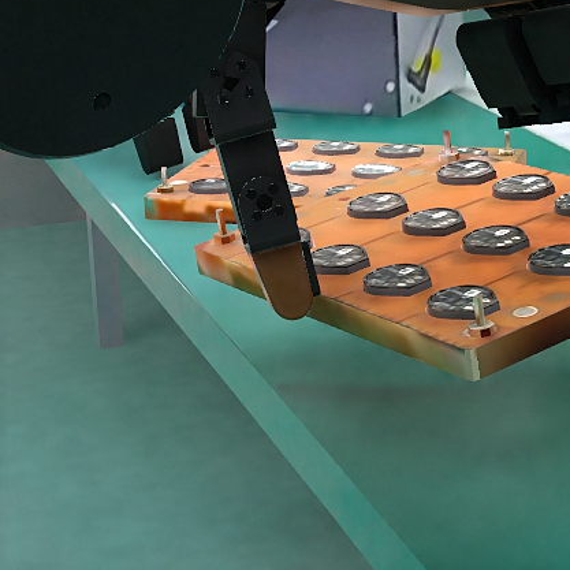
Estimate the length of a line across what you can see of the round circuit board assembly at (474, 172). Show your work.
Physical size ~ 2.8 cm
Endpoints: (436, 172), (496, 172)
Apparent size = 496 - 436 = 60 px
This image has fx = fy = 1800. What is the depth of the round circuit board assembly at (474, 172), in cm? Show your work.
Distance = focal length * physical size / apparent size = 1800 * 2.8 / 60 = 84.0 cm
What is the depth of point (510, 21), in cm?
62.1
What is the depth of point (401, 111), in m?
1.254
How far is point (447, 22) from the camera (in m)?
1.317
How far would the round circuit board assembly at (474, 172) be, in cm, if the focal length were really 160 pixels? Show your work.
Distance = focal length * physical size / apparent size = 160 * 2.8 / 60 = 7.5 cm
